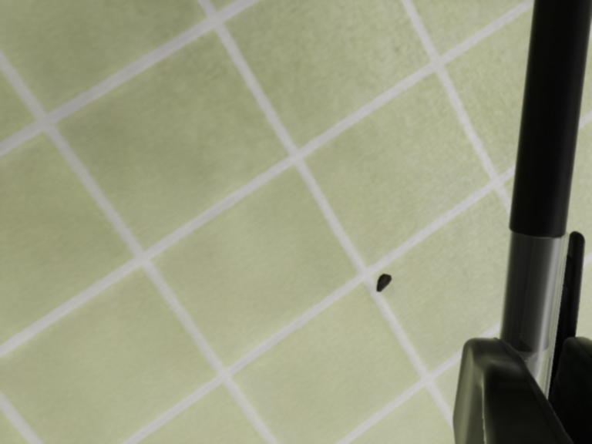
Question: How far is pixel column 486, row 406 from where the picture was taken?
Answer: 0.09 meters.

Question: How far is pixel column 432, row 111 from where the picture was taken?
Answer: 0.17 meters.

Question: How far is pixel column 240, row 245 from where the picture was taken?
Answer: 0.16 meters.

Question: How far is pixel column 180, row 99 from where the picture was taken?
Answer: 0.15 meters.

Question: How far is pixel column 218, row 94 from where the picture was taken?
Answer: 0.16 meters.

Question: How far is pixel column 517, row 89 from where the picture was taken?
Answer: 0.18 meters.

